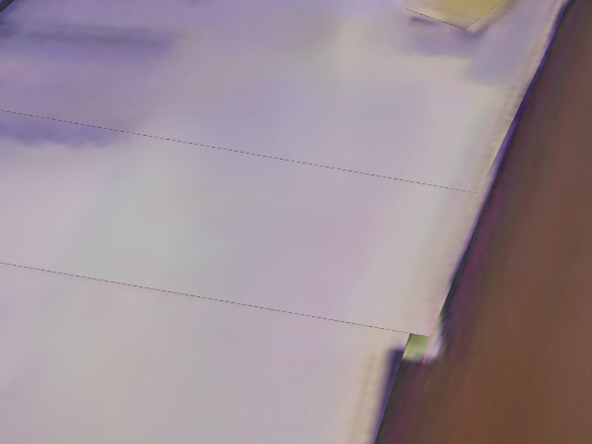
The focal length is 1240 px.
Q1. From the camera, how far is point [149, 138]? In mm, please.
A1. 420 mm

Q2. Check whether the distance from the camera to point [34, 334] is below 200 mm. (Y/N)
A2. N

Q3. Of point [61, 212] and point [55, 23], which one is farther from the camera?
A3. point [55, 23]

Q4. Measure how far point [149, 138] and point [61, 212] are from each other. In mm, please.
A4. 47 mm

